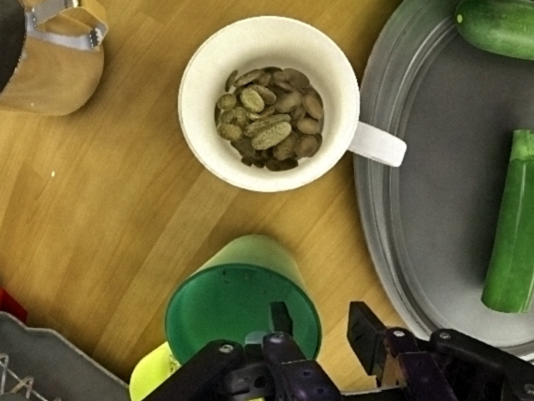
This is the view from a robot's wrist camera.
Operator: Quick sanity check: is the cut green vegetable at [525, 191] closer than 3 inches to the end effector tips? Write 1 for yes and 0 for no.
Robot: 0
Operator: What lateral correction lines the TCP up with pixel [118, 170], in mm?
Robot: 127 to the left
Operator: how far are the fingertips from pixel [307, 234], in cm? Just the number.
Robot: 7.2
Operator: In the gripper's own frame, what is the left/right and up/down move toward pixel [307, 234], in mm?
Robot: 6 to the right, 30 up
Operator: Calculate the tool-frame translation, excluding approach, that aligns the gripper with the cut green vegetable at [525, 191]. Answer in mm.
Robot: 146 to the right, 67 up
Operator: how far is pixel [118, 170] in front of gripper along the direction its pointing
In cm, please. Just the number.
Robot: 7.7
